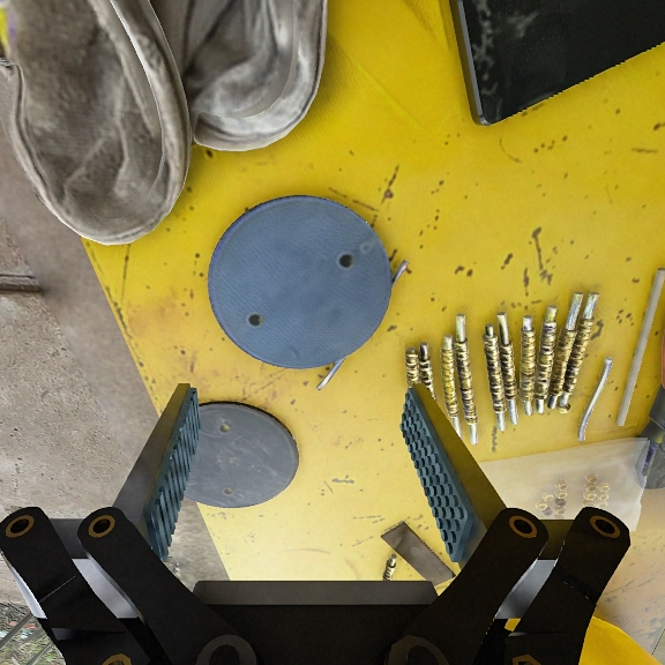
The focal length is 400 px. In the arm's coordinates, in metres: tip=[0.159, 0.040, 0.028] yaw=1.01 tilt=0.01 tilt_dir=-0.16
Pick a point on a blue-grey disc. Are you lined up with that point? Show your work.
Blue-grey disc: at (334, 294)
Going straight down, the gripper lands at: (297, 352)
Offset right in the image ≈ 0.018 m
Offset up in the image ≈ 0.032 m
Image right, in the arm's axes = (cos(yaw), sin(yaw)) = (cos(1.01), sin(1.01)) = (0.532, 0.847)
Image up, in the arm's axes = (-sin(yaw), cos(yaw)) = (-0.847, 0.532)
Move = offset right * image right + offset up * image up = 0.018 * (0.532, 0.847) + 0.032 * (-0.847, 0.532) = (-0.018, 0.032) m
Goal = tip + move = (0.159, 0.040) + (-0.018, 0.032) = (0.141, 0.072) m
Distance to move = sqrt((-0.018)^2 + 0.032^2) = 0.037 m
Lined up (within 0.02 m)? 0.037 >= 0.02, so no
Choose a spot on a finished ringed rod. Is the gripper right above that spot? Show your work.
Finished ringed rod: at (542, 373)
Going straight down, the gripper lands at: (297, 352)
Offset right in the image ≈ 0.130 m
Offset up in the image ≈ -0.013 m
Image right, in the arm's axes = (cos(yaw), sin(yaw)) = (cos(1.01), sin(1.01)) = (0.532, 0.847)
Image up, in the arm's axes = (-sin(yaw), cos(yaw)) = (-0.847, 0.532)
Move = offset right * image right + offset up * image up = 0.130 * (0.532, 0.847) + (-0.013) * (-0.847, 0.532) = (0.080, 0.103) m
Goal = tip + move = (0.159, 0.040) + (0.080, 0.103) = (0.239, 0.143) m
Distance to move = sqrt(0.080^2 + 0.103^2) = 0.130 m
Lined up (within 0.02 m)? 0.130 >= 0.02, so no
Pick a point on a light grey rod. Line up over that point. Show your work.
Light grey rod: at (627, 396)
Going straight down, the gripper lands at: (297, 352)
Offset right in the image ≈ 0.185 m
Offset up in the image ≈ -0.031 m
Image right, in the arm's axes = (cos(yaw), sin(yaw)) = (cos(1.01), sin(1.01)) = (0.532, 0.847)
Image up, in the arm's axes = (-sin(yaw), cos(yaw)) = (-0.847, 0.532)
Move = offset right * image right + offset up * image up = 0.185 * (0.532, 0.847) + (-0.031) * (-0.847, 0.532) = (0.125, 0.140) m
Goal = tip + move = (0.159, 0.040) + (0.125, 0.140) = (0.284, 0.180) m
Distance to move = sqrt(0.125^2 + 0.140^2) = 0.188 m
Lined up before moving (within 0.02 m)? 0.188 >= 0.02, so no
